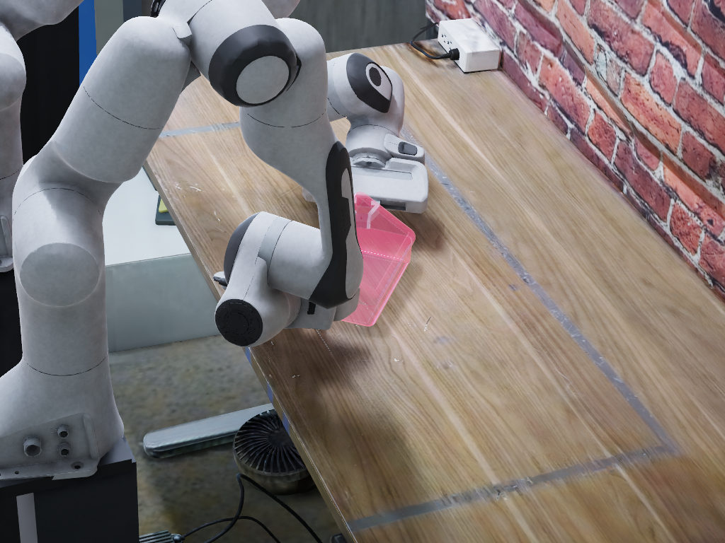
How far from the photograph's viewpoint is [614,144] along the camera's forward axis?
9.502ft

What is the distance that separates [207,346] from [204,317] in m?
0.070

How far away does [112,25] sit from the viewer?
434.7cm

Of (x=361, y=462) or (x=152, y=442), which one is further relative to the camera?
(x=152, y=442)

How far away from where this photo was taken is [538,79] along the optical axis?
3.125 m

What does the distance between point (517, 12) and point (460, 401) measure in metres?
1.028

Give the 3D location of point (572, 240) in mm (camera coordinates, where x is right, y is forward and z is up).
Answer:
(343, 2769, 51)

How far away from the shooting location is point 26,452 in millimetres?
2186

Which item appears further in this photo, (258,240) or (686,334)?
(686,334)

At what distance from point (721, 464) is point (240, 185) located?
97.4cm

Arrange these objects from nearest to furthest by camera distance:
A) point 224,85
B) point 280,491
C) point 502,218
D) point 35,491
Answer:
point 224,85 < point 35,491 < point 502,218 < point 280,491

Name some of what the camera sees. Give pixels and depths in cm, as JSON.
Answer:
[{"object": "white power socket box", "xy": [474, 49], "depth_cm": 321.6}]

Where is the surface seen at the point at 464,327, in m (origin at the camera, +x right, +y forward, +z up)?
(0.153, 2.555, -0.084)

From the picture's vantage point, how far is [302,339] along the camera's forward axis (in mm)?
2510

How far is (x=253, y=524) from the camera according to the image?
11.275 feet

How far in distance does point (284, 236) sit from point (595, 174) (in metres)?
0.850

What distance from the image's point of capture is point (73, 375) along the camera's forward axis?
217.1 centimetres

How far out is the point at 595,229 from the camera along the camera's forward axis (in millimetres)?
2799
